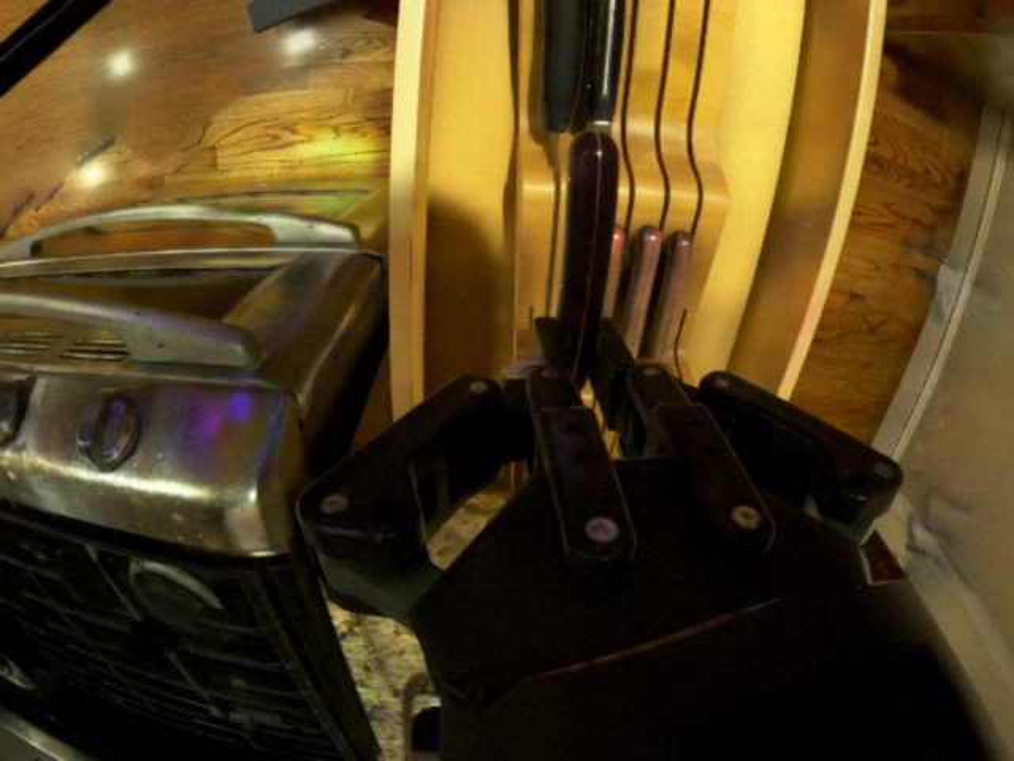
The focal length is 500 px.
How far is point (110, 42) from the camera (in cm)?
75.8
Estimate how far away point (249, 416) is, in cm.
25.8
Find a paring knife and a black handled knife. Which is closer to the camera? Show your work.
Paring knife: pixel (590, 187), depth ≈ 12.4 cm
Black handled knife: pixel (598, 111), depth ≈ 24.9 cm
Comparison: 12.4 < 24.9
Closer to the camera: paring knife
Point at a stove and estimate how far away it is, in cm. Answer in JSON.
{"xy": [184, 714], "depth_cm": 44.3}
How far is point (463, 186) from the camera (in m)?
0.325
